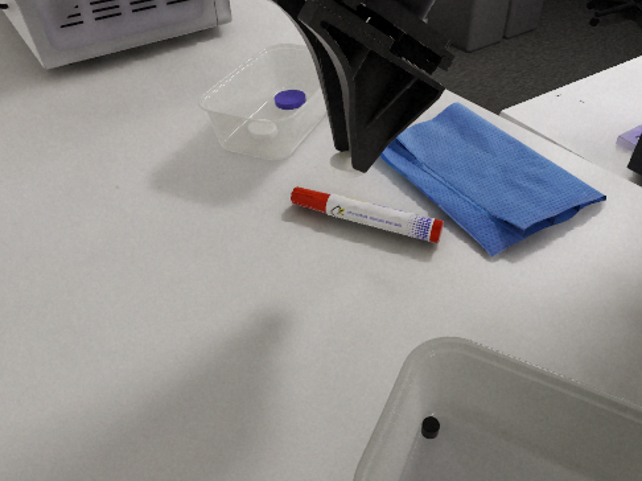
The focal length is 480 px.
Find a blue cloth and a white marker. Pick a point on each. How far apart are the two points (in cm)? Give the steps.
Blue cloth: pixel (480, 159), depth: about 47.3 cm
White marker: pixel (359, 208), depth: about 40.2 cm
Offset across the image: about 13.0 cm
Depth offset = 47.3 - 40.2 = 7.1 cm
Distance = sqrt(offset across the image^2 + depth offset^2) = sqrt(13.0^2 + 7.1^2) = 14.8 cm
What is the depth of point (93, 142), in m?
0.526
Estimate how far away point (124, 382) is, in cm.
30.2
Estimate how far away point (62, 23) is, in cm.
62.1
